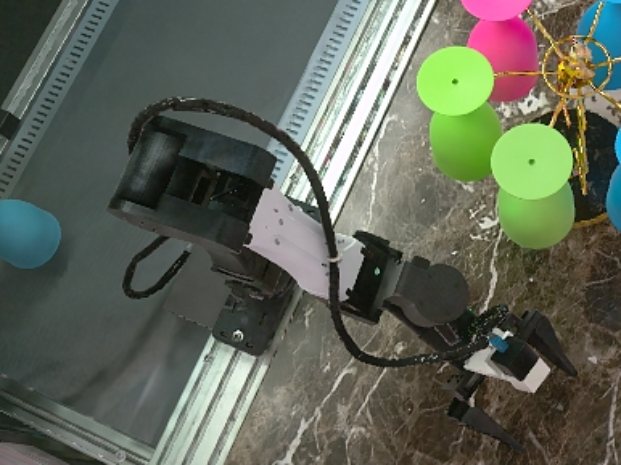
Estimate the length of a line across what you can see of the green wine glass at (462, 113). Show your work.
Actual span ≈ 6.6 cm
Opposite edges: (431, 118), (493, 109)
Apparent span = √((493 − 431)² + (118 − 109)²) = 63 px
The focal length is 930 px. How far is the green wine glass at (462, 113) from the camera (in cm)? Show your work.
Distance = focal length × actual span / apparent span = 930 × 6.6 / 63 = 97.4 cm
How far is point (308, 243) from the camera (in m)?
0.862
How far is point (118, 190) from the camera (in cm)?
79.4
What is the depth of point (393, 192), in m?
1.202
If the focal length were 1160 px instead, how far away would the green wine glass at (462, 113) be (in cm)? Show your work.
Distance = focal length × actual span / apparent span = 1160 × 6.6 / 63 = 121.5 cm
